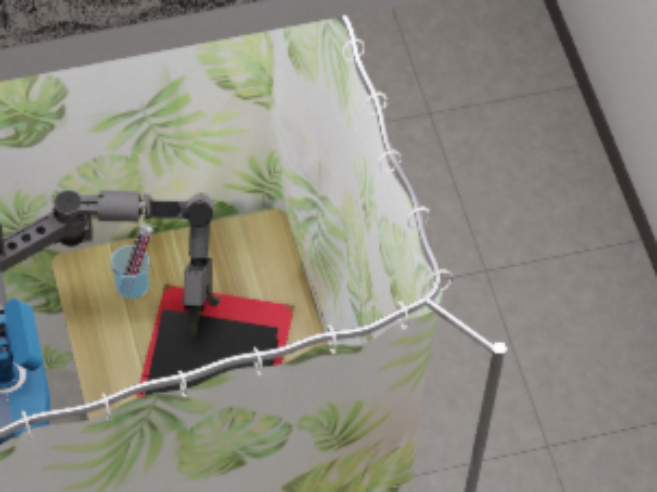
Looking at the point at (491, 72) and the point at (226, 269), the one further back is the point at (491, 72).
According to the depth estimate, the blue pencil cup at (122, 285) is 4.6 m from the camera.
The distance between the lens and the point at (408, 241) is 3.5 m.
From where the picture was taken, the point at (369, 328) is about 3.3 m away.
